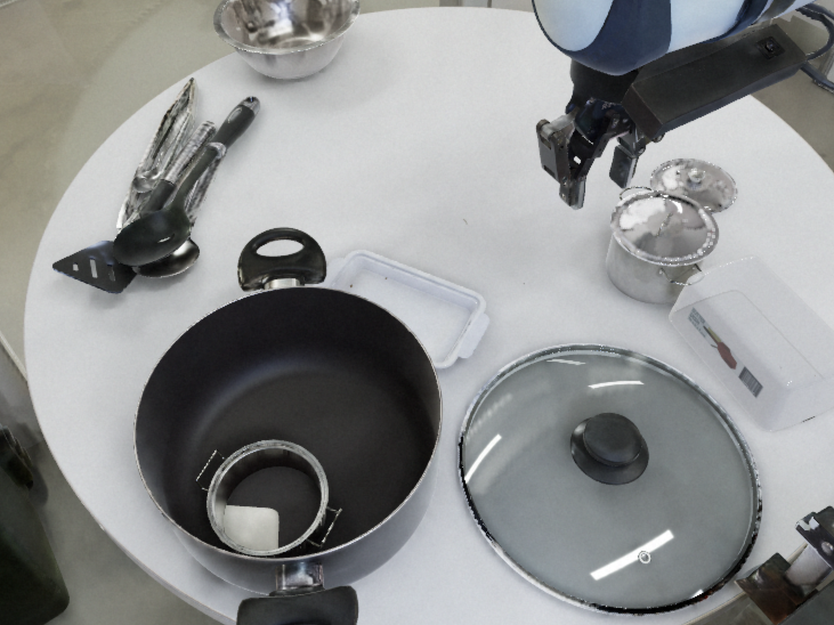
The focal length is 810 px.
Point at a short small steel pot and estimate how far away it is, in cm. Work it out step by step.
Pixel: (253, 527)
Endpoints: (209, 520), (327, 479)
Span in pixels = √((327 - 209)² + (520 - 479)²) = 125 px
True span ≈ 10.0 cm
Depth = focal length · true span / span in pixels = 810 · 10.0 / 125 = 64.8 cm
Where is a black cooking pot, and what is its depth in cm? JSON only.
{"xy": [371, 388], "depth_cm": 76.0}
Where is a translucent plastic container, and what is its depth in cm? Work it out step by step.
Pixel: (793, 345)
Endpoints: (721, 383), (803, 301)
Span in pixels = √((803 - 721)² + (383 - 301)²) = 116 px
True span ≈ 10.1 cm
Depth = focal length · true span / span in pixels = 810 · 10.1 / 116 = 70.5 cm
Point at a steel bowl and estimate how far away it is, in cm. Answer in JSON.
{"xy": [301, 34], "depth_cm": 118.1}
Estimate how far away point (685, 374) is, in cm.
73.8
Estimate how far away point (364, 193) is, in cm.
95.1
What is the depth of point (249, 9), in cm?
115.5
